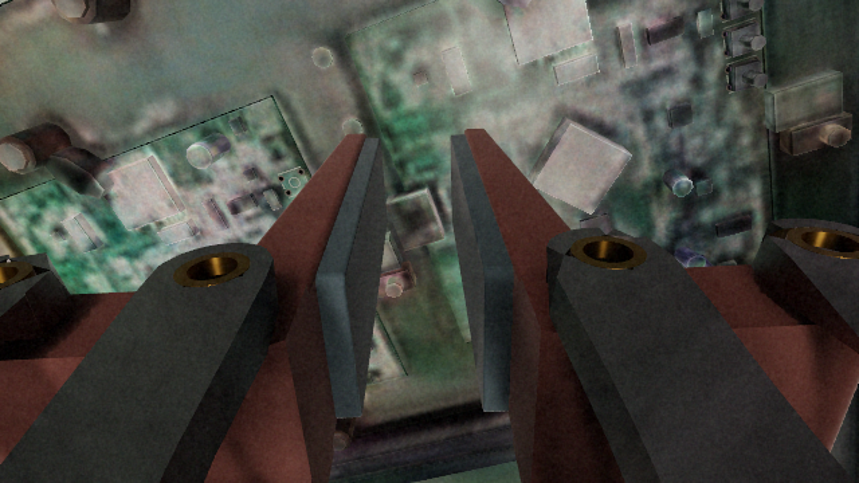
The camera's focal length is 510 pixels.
Input: Tell me whether the jaws would still fall short of the small dark component at (740,73) once pushed 1cm along their axis.
Output: Yes
Input: After going 1cm forward, am I still short of the surface at (544,12)?
Output: Yes
Input: From the fingertips, how far forward (along the gripper axis) is the surface at (407,12) (cm)? Answer in a sentence.
Output: The gripper's remaining advance to be level with the surface at (407,12) is 3.2cm.
Input: Looking at the image, how far left or right of the fingertips is the small dark component at (740,73) (cm)? Answer in a sentence.
Output: To be in line with the small dark component at (740,73), the fingertips should slide 7.8cm to the right.
Input: How far forward is the surface at (99,244), measured from the fingertips along where the gripper points (cm)? Answer in a sentence.
Output: The surface at (99,244) lies ahead of the gripper tips, along the gripper axis, by 3.8cm.
Input: Follow the gripper's pointing line: does it get within 1cm of the surface at (407,12)?
Output: No
Input: Determine if the surface at (544,12) is positioned left of the end effector.
Output: No
Input: How far must I translate sideways so my jaws align with the surface at (99,244) (cm)? Answer in a sentence.
Output: Taken left-right from the claw, the surface at (99,244) is located 9.6cm to the left.
